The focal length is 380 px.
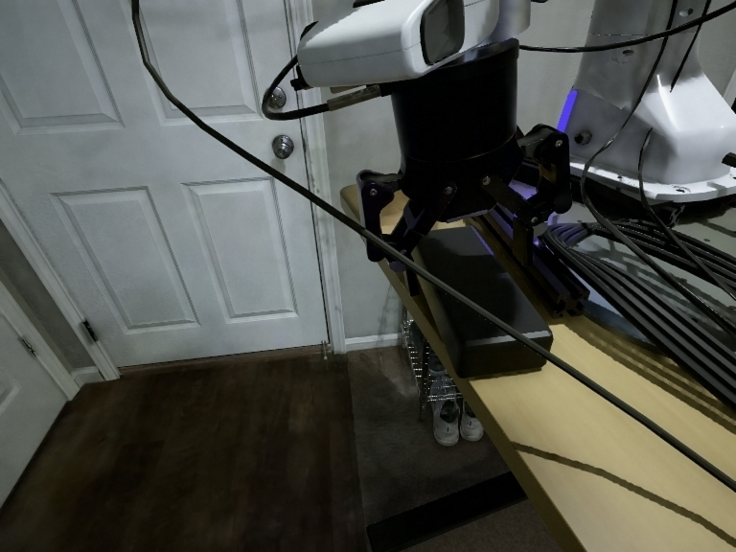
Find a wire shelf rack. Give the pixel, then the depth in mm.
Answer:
(424,402), 1357 mm

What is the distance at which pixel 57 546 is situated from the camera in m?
1.151

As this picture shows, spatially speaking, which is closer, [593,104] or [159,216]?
[593,104]

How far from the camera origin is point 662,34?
30.4cm

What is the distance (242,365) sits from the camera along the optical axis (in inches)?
67.36

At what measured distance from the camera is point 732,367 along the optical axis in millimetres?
236

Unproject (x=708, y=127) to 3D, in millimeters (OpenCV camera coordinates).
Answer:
(341, -148, 383)

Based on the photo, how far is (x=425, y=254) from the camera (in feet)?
1.105

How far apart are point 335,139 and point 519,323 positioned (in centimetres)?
108.7

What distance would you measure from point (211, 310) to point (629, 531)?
61.36 inches

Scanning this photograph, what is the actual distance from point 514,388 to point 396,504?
114.6 cm

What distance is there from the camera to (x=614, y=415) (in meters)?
0.236

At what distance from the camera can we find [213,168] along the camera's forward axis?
122.7cm

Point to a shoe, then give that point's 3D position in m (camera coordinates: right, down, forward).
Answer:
(447, 436), at (0.277, 0.561, 1.338)

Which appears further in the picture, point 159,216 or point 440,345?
point 159,216

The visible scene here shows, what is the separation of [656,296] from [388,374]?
142.2cm

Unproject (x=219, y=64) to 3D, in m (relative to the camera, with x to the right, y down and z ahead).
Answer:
(-0.414, -0.590, 1.069)

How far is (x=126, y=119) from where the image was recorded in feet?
3.665
